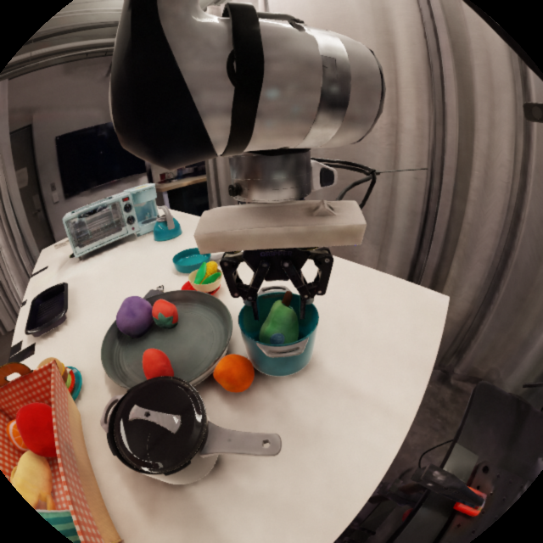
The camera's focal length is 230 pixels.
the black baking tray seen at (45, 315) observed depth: 43.4 cm.
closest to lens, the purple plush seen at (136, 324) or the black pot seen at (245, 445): The black pot.
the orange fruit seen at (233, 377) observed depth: 27.6 cm.
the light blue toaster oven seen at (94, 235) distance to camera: 74.6 cm.
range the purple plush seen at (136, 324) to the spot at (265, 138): 38.4 cm.
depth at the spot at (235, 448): 16.7 cm.
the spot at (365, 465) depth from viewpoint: 18.8 cm.
